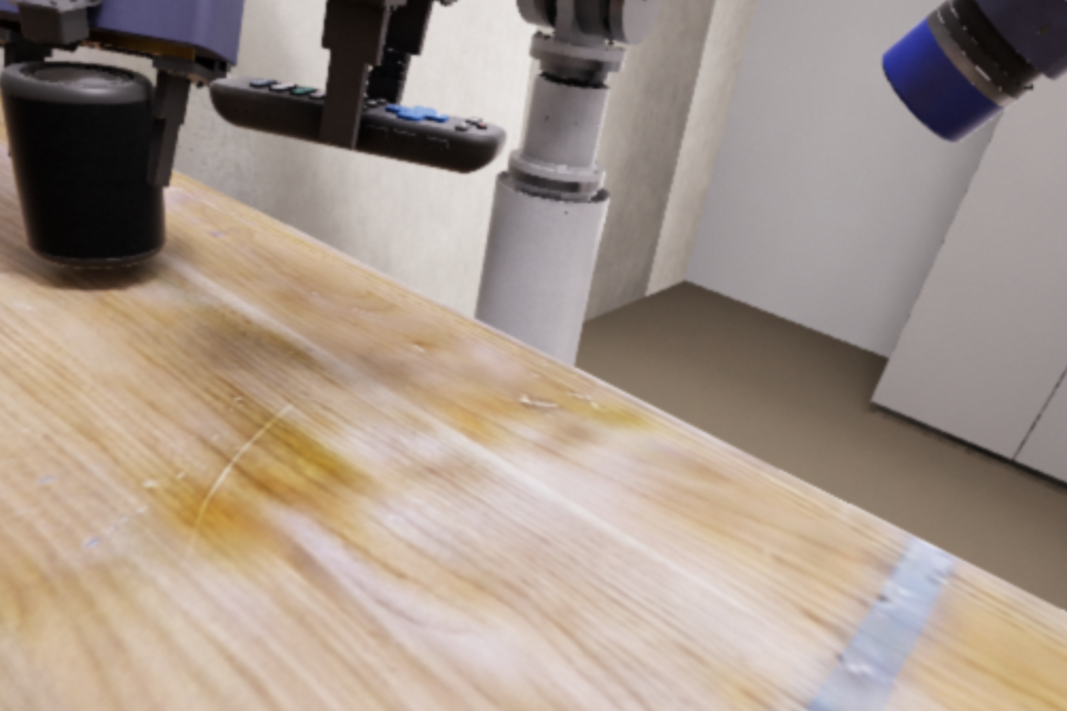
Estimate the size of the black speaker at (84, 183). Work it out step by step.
Actual span ≈ 12.2 cm
Edge pixels: (73, 61), (93, 268)
Span in the image = √((93 − 73)² + (268 − 61)²) = 208 px
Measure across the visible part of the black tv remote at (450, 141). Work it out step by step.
Actual span ≈ 6.4 cm
Edge pixels: (360, 122), (501, 152)
Span in the image = √((501 − 360)² + (152 − 122)²) = 144 px
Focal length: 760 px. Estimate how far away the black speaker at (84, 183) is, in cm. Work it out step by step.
Depth = focal length × actual span ÷ span in the image = 760 × 12.2 ÷ 208 = 44.6 cm
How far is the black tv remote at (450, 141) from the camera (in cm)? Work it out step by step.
Depth = focal length × actual span ÷ span in the image = 760 × 6.4 ÷ 144 = 33.8 cm
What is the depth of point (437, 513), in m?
0.318
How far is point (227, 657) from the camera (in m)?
0.243
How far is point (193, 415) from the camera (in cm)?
35.5
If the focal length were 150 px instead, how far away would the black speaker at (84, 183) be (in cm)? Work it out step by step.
Depth = focal length × actual span ÷ span in the image = 150 × 12.2 ÷ 208 = 8.8 cm
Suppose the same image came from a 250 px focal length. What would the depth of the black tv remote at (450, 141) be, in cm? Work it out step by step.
Depth = focal length × actual span ÷ span in the image = 250 × 6.4 ÷ 144 = 11.1 cm
